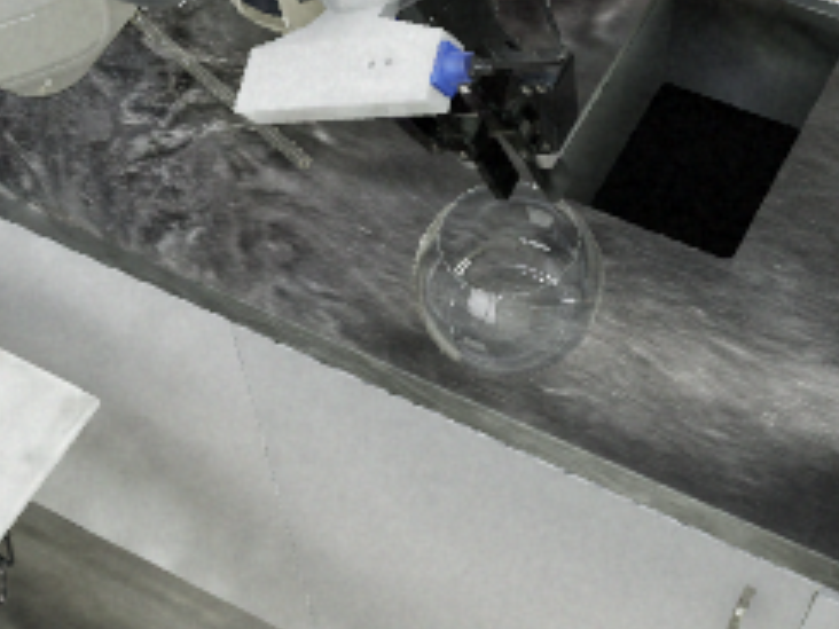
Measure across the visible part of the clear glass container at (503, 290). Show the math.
Real span ≈ 12.3 cm
Edge pixels: (440, 348), (575, 213)
Span in the image = sqrt((575 - 440)^2 + (348 - 213)^2) = 191 px
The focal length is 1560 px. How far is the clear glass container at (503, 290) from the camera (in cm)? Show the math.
Distance from the camera = focal length * real span / span in the image = 1560 * 12.3 / 191 = 100.5 cm
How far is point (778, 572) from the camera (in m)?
1.024
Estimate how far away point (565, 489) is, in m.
1.090
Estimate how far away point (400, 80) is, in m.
0.767
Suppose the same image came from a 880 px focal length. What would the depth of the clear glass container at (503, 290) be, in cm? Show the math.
Distance from the camera = focal length * real span / span in the image = 880 * 12.3 / 191 = 56.7 cm
